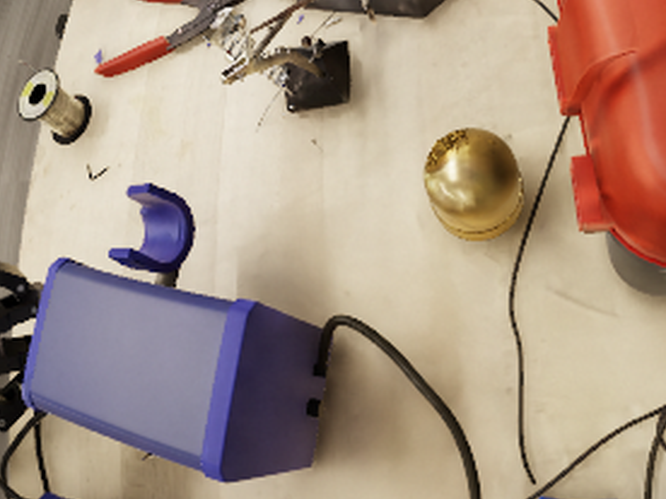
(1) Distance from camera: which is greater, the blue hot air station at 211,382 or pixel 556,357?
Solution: pixel 556,357
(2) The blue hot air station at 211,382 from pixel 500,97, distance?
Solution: 30.0cm
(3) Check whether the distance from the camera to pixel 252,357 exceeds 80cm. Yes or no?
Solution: no
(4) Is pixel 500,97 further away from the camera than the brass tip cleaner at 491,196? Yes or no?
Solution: yes
